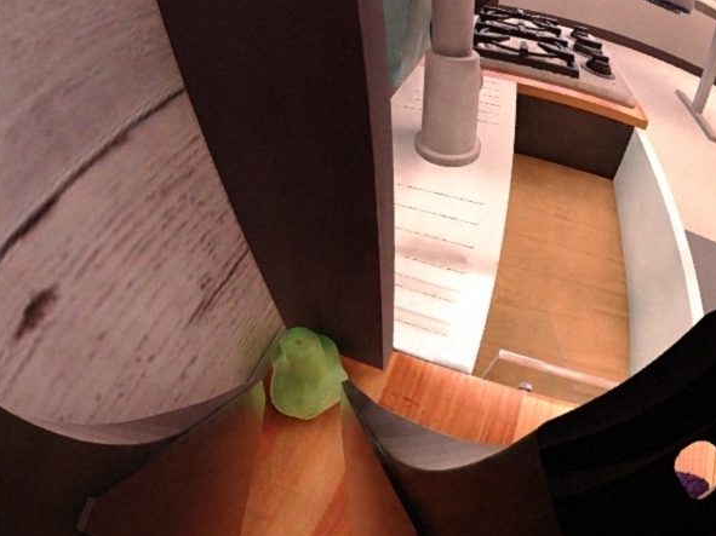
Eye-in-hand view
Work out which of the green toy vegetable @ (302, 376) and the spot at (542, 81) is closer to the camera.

the green toy vegetable @ (302, 376)

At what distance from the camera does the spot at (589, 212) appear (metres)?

about 0.321 m

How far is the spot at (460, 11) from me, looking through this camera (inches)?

about 6.0 in

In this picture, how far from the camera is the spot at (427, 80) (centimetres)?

about 19.4 cm

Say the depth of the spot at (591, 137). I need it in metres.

about 0.319 m

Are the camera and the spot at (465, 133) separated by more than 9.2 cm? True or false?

true

